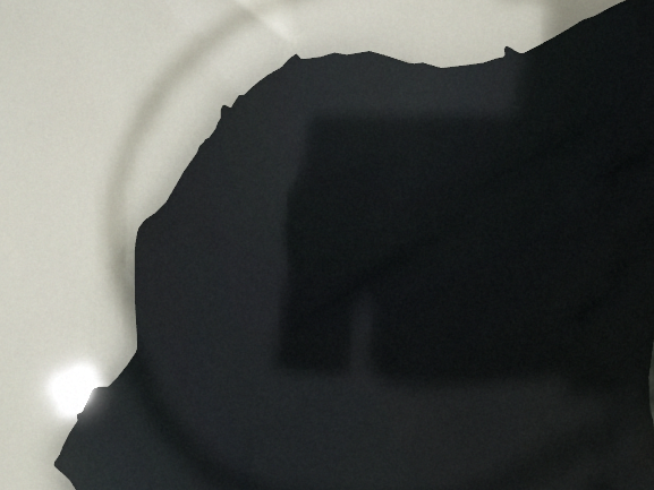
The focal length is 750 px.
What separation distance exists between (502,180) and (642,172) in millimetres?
39

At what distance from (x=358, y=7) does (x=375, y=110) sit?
6.1 cm

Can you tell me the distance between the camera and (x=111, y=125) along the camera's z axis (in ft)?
0.875

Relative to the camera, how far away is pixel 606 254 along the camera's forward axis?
225mm

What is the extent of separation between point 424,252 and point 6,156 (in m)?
0.152

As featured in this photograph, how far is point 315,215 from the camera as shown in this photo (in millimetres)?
231

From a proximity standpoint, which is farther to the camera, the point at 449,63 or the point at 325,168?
the point at 449,63

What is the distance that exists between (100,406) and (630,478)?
172 millimetres

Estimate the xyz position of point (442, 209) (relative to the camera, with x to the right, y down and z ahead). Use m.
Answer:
(0.034, -0.010, 0.225)

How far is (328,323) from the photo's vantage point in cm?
22.6

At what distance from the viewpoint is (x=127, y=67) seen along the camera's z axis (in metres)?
0.267

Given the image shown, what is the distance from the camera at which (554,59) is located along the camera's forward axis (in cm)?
21.2

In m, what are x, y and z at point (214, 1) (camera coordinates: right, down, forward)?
(-0.040, -0.087, 0.269)

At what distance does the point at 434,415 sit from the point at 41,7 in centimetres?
19.5

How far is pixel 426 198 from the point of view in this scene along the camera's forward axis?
22.4 cm

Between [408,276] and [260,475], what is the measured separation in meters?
0.074

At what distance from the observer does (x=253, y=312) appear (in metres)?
0.230

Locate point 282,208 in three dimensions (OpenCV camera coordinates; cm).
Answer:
(-1.4, -1.1, 23.4)

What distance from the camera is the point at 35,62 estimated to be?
26.7 cm

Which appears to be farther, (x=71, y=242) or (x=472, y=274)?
(x=71, y=242)

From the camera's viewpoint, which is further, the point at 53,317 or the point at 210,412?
the point at 53,317
